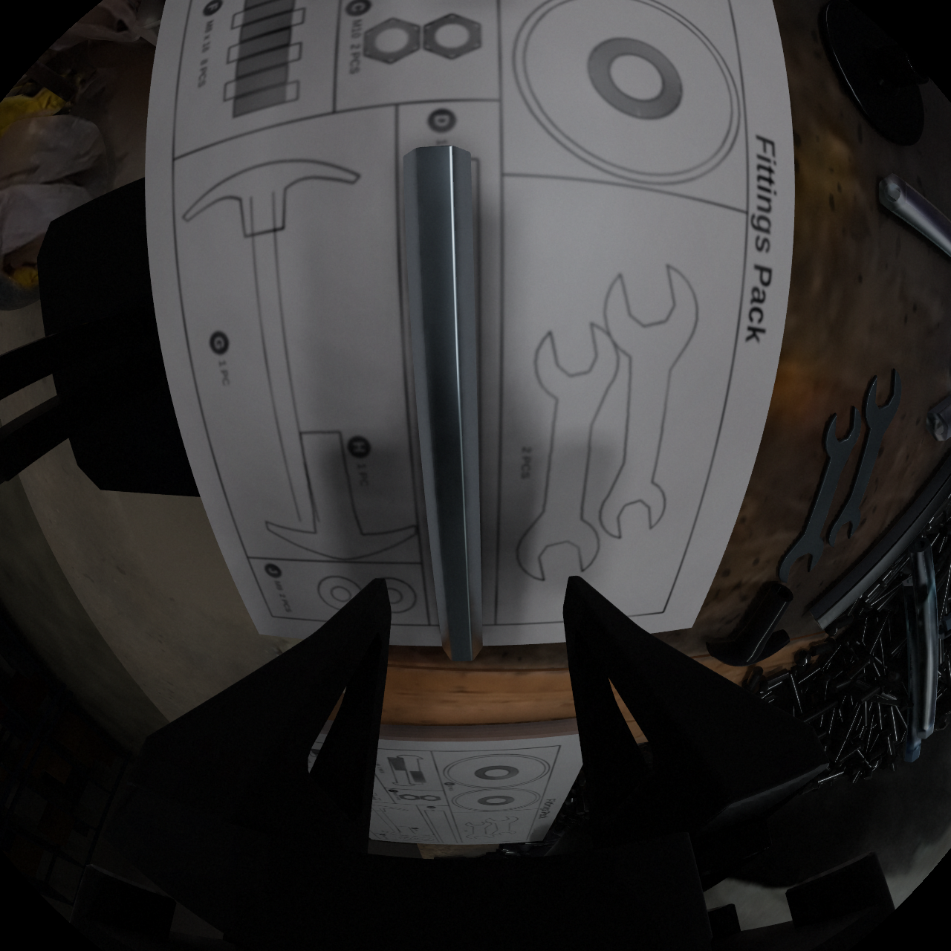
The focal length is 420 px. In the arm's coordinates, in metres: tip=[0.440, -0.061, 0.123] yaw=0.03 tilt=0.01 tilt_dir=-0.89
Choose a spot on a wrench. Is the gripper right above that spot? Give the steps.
Wrench: pixel (811, 535)
Going straight down, the gripper lands at: (475, 524)
Error right in the picture ≈ 0.172 m
Error up in the picture ≈ -0.025 m
Picture right, in the arm's axes = (cos(yaw), sin(yaw)) = (cos(0.03), sin(0.03)) = (1.000, 0.030)
Picture up, in the arm's axes = (-sin(yaw), cos(yaw)) = (-0.030, 1.000)
Move = error right × picture right + error up × picture up = 0.172 × (1.000, 0.030) + (-0.025) × (-0.030, 1.000) = (0.173, -0.020) m
Goal = tip + move = (0.440, -0.061) + (0.173, -0.020) = (0.613, -0.081) m
Distance to move = √(0.173² + (-0.020)²) = 0.174 m
Lined up (within 0.02 m)? 0.174 ≥ 0.02, so no
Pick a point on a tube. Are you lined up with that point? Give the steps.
Tube: pixel (428, 270)
Going straight down, the gripper lands at: (475, 524)
Error right in the picture ≈ -0.012 m
Error up in the picture ≈ 0.081 m
Picture right, in the arm's axes = (cos(yaw), sin(yaw)) = (cos(0.03), sin(0.03)) = (1.000, 0.030)
Picture up, in the arm's axes = (-sin(yaw), cos(yaw)) = (-0.030, 1.000)
Move = error right × picture right + error up × picture up = -0.012 × (1.000, 0.030) + 0.081 × (-0.030, 1.000) = (-0.014, 0.081) m
Goal = tip + move = (0.440, -0.061) + (-0.014, 0.081) = (0.426, 0.020) m
Distance to move = √((-0.014)² + 0.081²) = 0.082 m
Lined up (within 0.02 m)? 0.082 ≥ 0.02, so no
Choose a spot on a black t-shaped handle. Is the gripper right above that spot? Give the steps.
Black t-shaped handle: pixel (752, 649)
Going straight down, the gripper lands at: (475, 524)
Error right in the picture ≈ 0.155 m
Error up in the picture ≈ -0.093 m
Picture right, in the arm's axes = (cos(yaw), sin(yaw)) = (cos(0.03), sin(0.03)) = (1.000, 0.030)
Picture up, in the arm's axes = (-sin(yaw), cos(yaw)) = (-0.030, 1.000)
Move = error right × picture right + error up × picture up = 0.155 × (1.000, 0.030) + (-0.093) × (-0.030, 1.000) = (0.158, -0.088) m
Goal = tip + move = (0.440, -0.061) + (0.158, -0.088) = (0.598, -0.149) m
Distance to move = √(0.158² + (-0.088)²) = 0.181 m
Lined up (within 0.02 m)? 0.181 ≥ 0.02, so no
